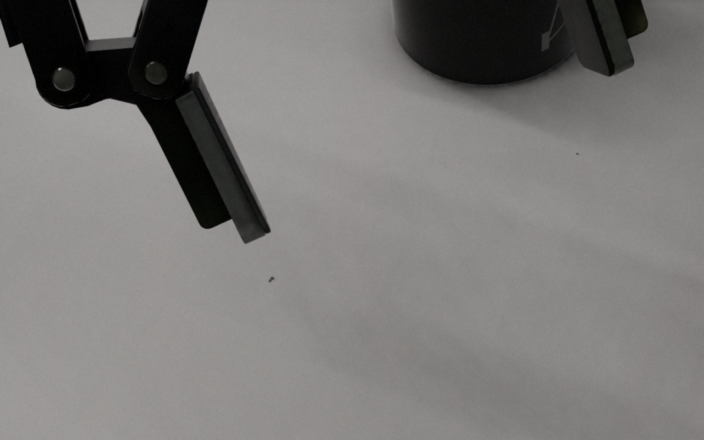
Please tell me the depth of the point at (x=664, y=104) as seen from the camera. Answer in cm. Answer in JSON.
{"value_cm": 51.1}
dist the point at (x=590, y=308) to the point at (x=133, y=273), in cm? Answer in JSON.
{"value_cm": 17.0}
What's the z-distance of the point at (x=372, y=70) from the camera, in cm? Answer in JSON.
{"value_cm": 53.8}
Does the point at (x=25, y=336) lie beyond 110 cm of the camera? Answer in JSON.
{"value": false}
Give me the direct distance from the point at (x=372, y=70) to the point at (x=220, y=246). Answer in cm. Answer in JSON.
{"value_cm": 10.5}
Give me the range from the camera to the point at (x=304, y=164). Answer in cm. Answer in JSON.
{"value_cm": 51.1}
